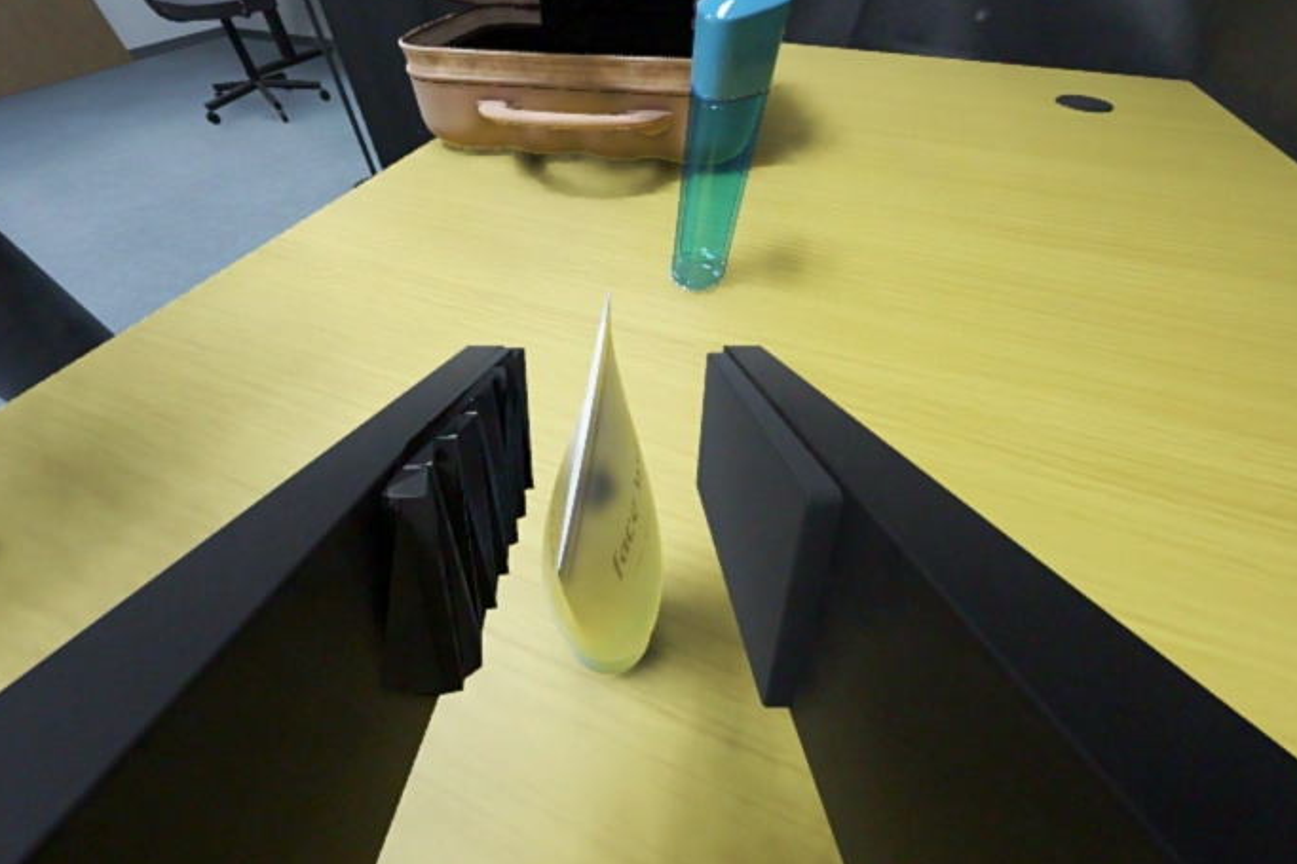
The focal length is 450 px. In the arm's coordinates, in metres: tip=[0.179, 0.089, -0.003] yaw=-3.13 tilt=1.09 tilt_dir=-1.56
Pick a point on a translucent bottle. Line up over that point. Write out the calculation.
Translucent bottle: pixel (703, 190)
Spot straight below the gripper: (613, 580)
Error right in the image ≈ 0.046 m
Error up in the image ≈ 0.196 m
Image right, in the arm's axes = (cos(yaw), sin(yaw)) = (cos(-3.13), sin(-3.13)) = (-1.000, -0.012)
Image up, in the arm's axes = (-sin(yaw), cos(yaw)) = (0.012, -1.000)
Move = error right × image right + error up × image up = 0.046 × (-1.000, -0.012) + 0.196 × (0.012, -1.000) = (-0.044, -0.197) m
Goal = tip + move = (0.179, 0.089) + (-0.044, -0.197) = (0.135, -0.108) m
Distance to move = √((-0.044)² + (-0.197)²) = 0.202 m
Lined up already (within 0.02 m)? 0.202 ≥ 0.02, so no
